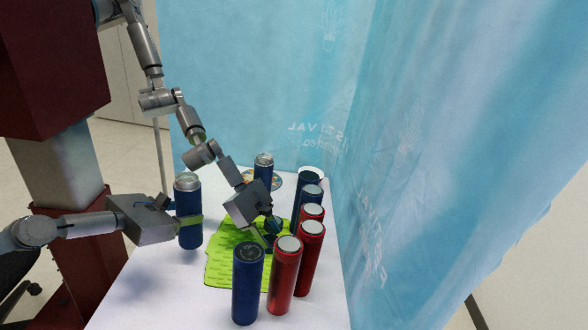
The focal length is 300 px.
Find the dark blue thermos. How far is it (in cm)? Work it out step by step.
Location: (193, 205)
Edge pixels: (185, 171), (189, 215)
Size in pixels = √((189 - 185)² + (215 - 171)²) = 44 px
Actual size ≈ 10.6 cm
Distance from the camera = focal length · actual size / size in pixels = 300 · 10.6 / 44 = 72.3 cm
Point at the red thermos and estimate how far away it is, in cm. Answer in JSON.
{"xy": [289, 272], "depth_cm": 63.7}
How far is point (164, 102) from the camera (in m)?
0.87
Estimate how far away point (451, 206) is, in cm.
42.4
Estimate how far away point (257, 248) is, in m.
0.60
